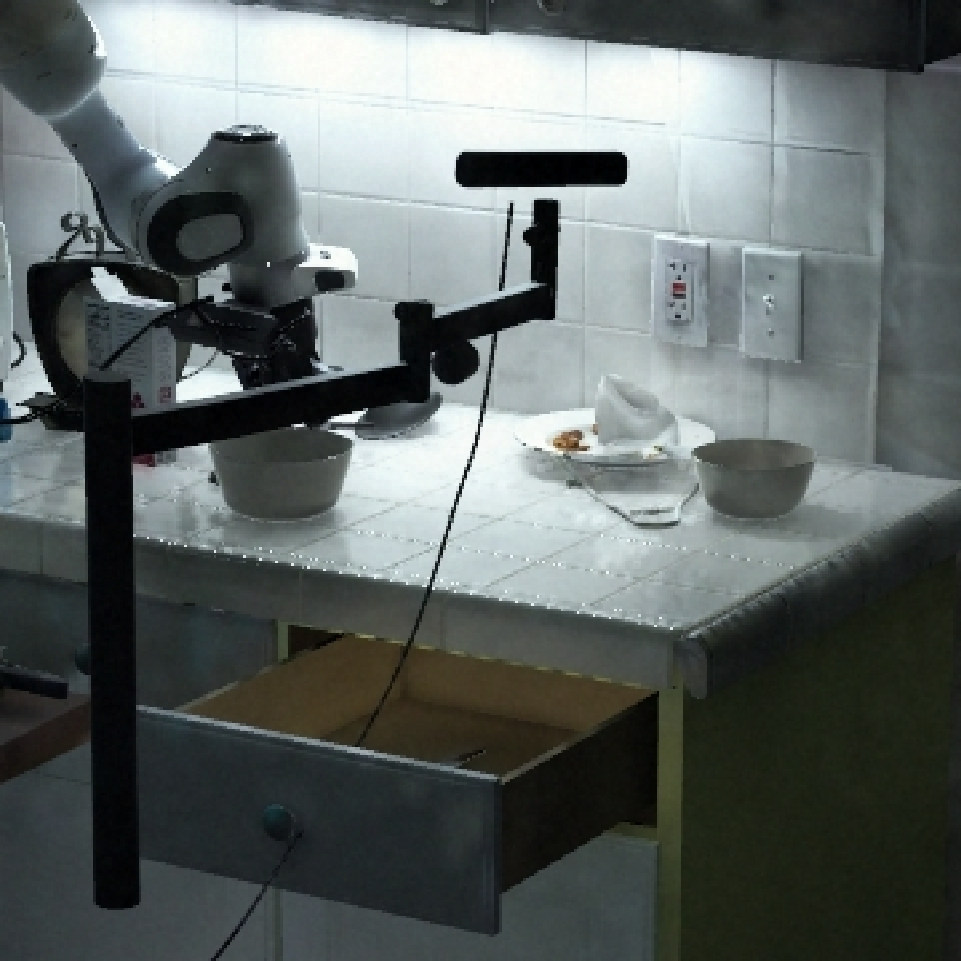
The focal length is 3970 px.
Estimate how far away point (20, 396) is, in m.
4.415
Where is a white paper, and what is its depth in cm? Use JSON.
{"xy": [633, 420], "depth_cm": 405.9}
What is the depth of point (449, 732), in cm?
383.3
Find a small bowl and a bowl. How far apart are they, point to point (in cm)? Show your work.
Small bowl: pixel (738, 492), depth ≈ 390.0 cm
Bowl: pixel (300, 468), depth ≈ 387.1 cm
Offset in the image plane ≈ 42.9 cm
Depth offset = 390.0 − 387.1 = 2.9 cm
Distance = √(offset in the image plane² + depth offset²) = √(42.9² + 2.9²) = 43.0 cm
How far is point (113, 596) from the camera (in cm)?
319.0
